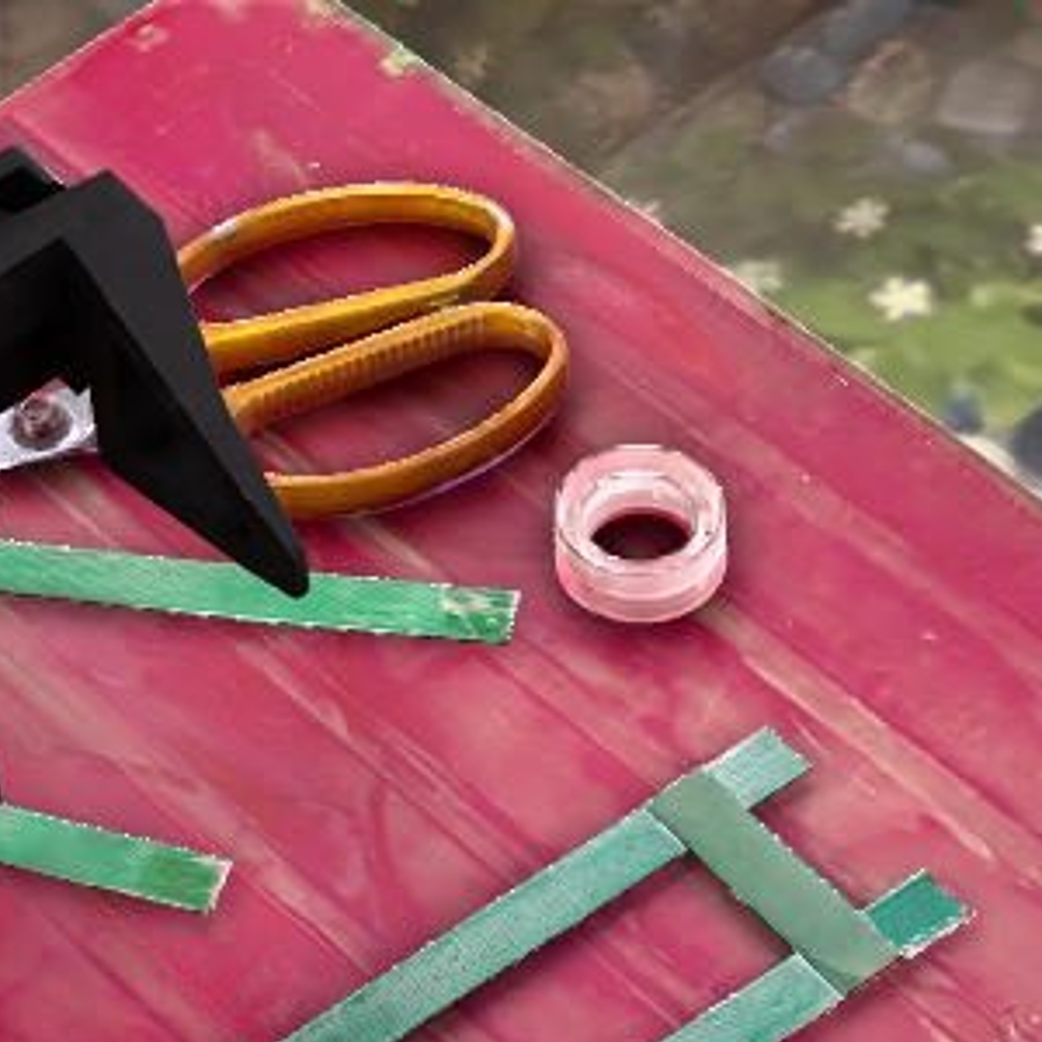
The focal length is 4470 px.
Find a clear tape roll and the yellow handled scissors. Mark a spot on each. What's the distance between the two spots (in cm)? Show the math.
Clear tape roll: at (661, 481), depth ≈ 102.5 cm
Yellow handled scissors: at (453, 307), depth ≈ 107.8 cm
Difference in the image plane ≈ 6.3 cm
Depth difference = 107.8 - 102.5 = 5.3 cm
Straight-line distance = √(difference in the image plane² + depth difference²) = √(6.3² + 5.3²) = 8.2 cm
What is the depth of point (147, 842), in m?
0.991
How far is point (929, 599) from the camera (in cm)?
101.3
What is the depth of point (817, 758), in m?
0.988
